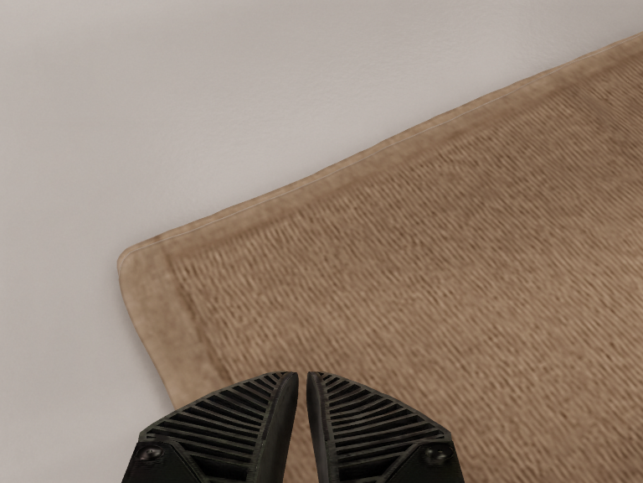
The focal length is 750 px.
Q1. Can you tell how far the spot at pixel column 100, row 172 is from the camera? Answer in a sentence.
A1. From the lens, the spot at pixel column 100, row 172 is about 11.2 inches away.

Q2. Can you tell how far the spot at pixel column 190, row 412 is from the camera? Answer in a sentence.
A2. From the lens, the spot at pixel column 190, row 412 is about 6.6 inches away.

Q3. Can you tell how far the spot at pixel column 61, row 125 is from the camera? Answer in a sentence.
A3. From the lens, the spot at pixel column 61, row 125 is about 11.8 inches away.

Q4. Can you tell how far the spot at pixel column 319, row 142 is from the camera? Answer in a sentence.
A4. From the lens, the spot at pixel column 319, row 142 is about 11.6 inches away.

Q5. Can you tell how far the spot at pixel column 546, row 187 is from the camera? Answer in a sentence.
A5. From the lens, the spot at pixel column 546, row 187 is about 10.9 inches away.

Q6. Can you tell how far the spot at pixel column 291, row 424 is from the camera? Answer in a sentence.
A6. From the lens, the spot at pixel column 291, row 424 is about 7.5 inches away.

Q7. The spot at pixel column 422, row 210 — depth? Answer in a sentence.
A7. Judging by eye, the spot at pixel column 422, row 210 is 10.6 inches from the camera.

